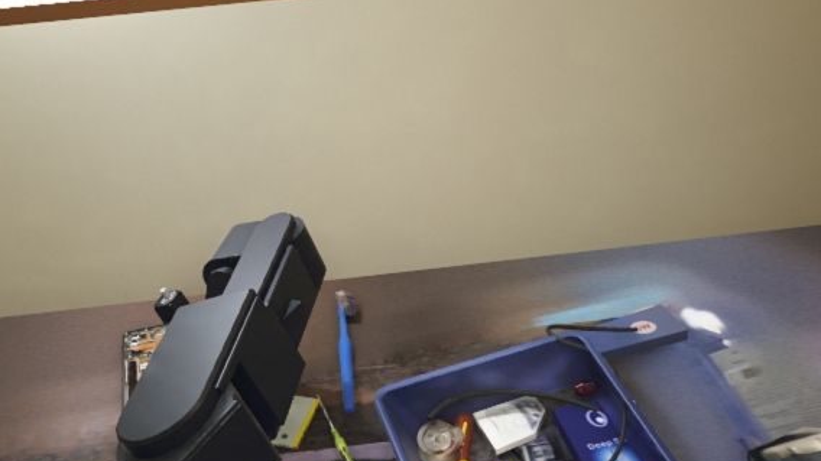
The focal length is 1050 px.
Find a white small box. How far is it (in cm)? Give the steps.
Position in the image: (515, 429)
Edges: (483, 434), (544, 409)
Span in the image = √((544 - 483)² + (434 - 409)²) = 66 px
Actual span ≈ 7.5 cm
Depth = focal length × actual span / span in the image = 1050 × 7.5 / 66 = 119.3 cm
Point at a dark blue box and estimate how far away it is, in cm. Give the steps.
Position in the image: (587, 440)
Edges: (566, 445), (612, 420)
Span in the image = √((612 - 566)² + (445 - 420)²) = 52 px
Actual span ≈ 5.7 cm
Depth = focal length × actual span / span in the image = 1050 × 5.7 / 52 = 115.1 cm
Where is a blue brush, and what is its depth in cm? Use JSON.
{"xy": [349, 408], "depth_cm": 117.0}
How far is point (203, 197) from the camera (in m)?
1.313
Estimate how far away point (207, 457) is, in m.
0.768
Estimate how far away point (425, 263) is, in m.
1.404
